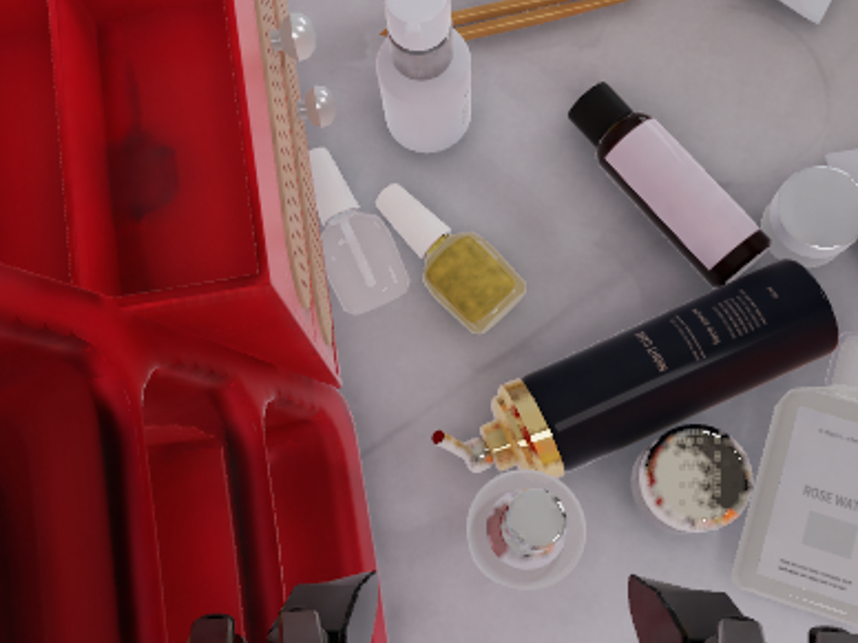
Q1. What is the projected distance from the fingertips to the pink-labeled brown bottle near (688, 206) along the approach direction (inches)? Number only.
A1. 8.1

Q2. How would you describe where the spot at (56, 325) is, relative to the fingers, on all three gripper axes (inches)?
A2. left: 4.1, up: 2.3, forward: 0.3

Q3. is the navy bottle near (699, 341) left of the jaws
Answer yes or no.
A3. No

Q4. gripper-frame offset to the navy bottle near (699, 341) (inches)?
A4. right: 3.1, up: 1.7, forward: 7.0

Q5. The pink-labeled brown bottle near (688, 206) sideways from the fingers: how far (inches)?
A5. right: 3.2

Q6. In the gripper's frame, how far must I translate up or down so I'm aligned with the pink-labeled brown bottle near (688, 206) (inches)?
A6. up: 3.8

